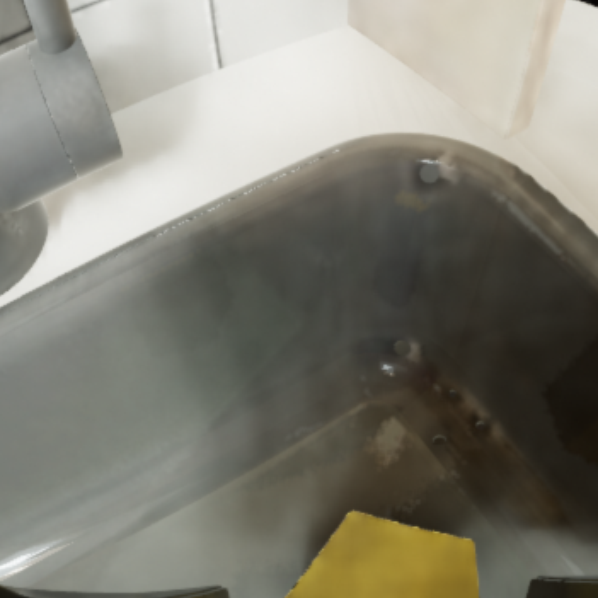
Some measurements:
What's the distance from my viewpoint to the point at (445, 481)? Roughly 140 mm from the viewpoint.
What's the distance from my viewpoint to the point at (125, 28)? Roughly 122 mm from the viewpoint.
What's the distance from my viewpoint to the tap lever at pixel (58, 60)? Roughly 87 mm from the viewpoint.
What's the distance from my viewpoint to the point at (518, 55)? Roughly 106 mm from the viewpoint.
